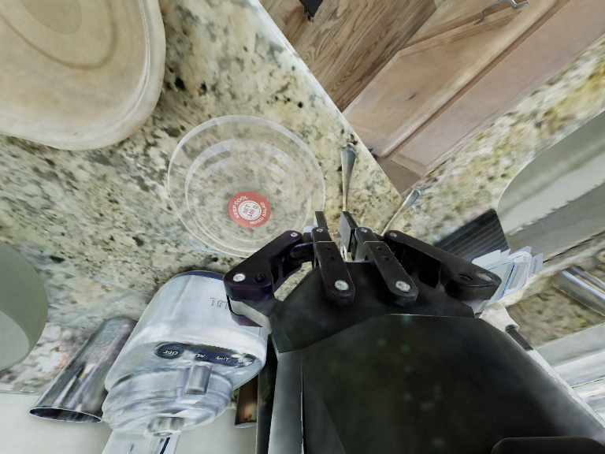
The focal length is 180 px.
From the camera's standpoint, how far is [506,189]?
0.611 metres

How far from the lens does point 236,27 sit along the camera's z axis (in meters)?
0.169

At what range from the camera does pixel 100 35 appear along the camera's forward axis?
6.28 inches

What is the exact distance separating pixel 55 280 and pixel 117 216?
19.2 centimetres

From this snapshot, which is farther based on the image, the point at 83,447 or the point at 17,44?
the point at 83,447

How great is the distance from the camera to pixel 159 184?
0.239 m

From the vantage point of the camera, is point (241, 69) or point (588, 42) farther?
point (588, 42)

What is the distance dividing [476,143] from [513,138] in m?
0.047

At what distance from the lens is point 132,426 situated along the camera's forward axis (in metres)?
0.266

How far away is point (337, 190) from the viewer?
27.6 centimetres

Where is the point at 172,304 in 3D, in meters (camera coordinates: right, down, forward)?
(-0.184, 0.110, 0.260)

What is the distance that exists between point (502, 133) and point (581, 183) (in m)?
0.588

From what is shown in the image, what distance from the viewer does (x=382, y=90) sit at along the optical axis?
2.355ft

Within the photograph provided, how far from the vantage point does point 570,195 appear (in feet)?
1.742

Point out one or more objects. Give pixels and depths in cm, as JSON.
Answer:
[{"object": "clear lid", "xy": [239, 195], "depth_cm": 21.9}, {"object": "cabinet door", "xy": [414, 75], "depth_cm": 59.3}]

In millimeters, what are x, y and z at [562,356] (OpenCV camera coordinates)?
(684, 341, 479)

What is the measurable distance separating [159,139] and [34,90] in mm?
92

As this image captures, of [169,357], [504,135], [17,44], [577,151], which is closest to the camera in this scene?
[17,44]
